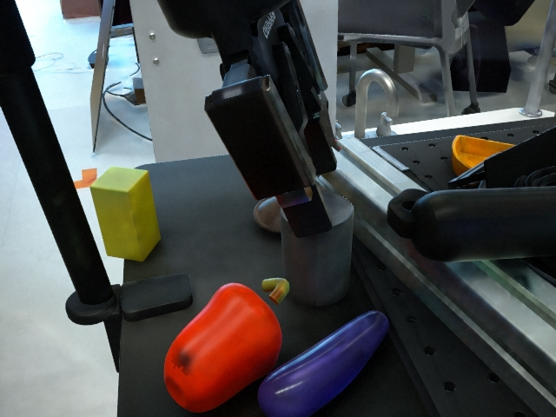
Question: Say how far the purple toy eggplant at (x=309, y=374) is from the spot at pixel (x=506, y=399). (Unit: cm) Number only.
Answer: 10.1

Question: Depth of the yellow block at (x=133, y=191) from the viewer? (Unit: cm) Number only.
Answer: 40.4

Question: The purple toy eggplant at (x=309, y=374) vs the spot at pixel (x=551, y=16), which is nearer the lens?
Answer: purple toy eggplant at (x=309, y=374)

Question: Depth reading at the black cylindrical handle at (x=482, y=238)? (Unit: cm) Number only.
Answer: 30.8

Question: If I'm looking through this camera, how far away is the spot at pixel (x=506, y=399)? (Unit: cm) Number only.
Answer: 30.7

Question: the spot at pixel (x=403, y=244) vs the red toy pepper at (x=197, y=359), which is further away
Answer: spot at pixel (x=403, y=244)

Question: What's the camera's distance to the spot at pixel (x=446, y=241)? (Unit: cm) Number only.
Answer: 30.6

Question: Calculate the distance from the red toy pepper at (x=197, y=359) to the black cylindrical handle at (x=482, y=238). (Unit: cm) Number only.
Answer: 15.6

